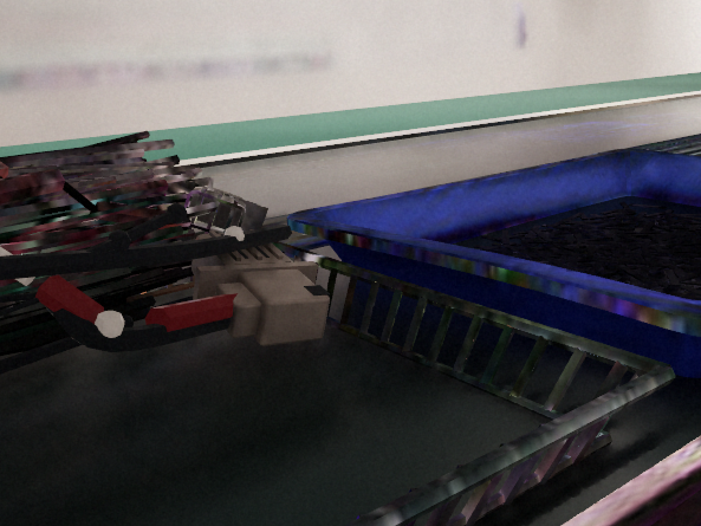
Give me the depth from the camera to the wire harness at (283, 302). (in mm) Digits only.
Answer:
335
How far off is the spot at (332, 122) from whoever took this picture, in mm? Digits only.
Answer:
1374
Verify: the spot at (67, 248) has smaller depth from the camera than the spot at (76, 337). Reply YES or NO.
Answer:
NO
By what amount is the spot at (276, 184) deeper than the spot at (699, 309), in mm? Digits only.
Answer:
538
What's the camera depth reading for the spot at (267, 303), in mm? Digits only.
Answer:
332
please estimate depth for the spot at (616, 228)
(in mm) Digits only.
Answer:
495
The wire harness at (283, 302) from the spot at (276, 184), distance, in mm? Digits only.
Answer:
468
